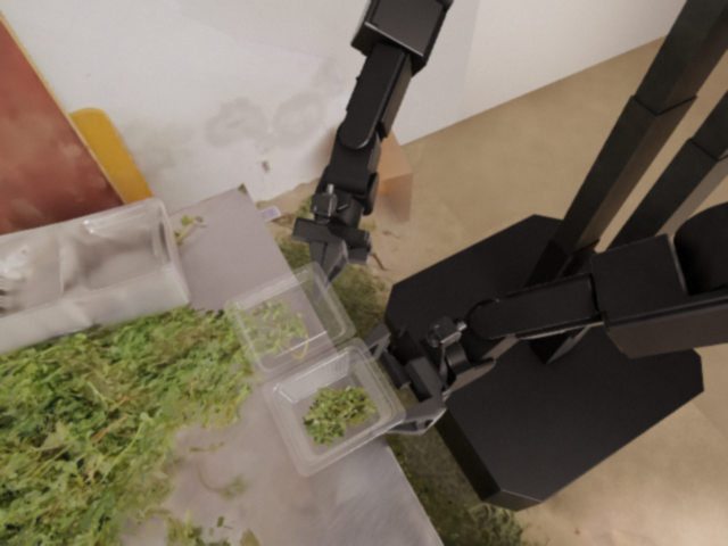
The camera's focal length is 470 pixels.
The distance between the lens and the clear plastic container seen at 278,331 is 58.1 centimetres.
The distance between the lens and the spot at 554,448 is 103.7 centimetres.
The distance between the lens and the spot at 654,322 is 45.6 centimetres.
